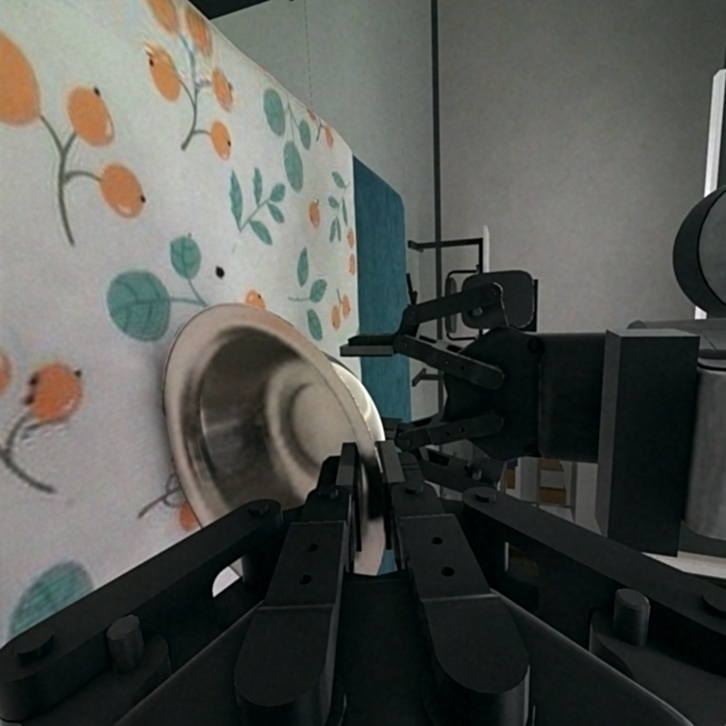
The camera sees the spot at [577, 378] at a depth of 8 inches.
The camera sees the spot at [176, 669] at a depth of 3 inches.
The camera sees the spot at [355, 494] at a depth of 5 inches.
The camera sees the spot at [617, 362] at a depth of 6 inches.
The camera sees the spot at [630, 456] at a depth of 6 inches.
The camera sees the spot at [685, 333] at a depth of 6 inches.
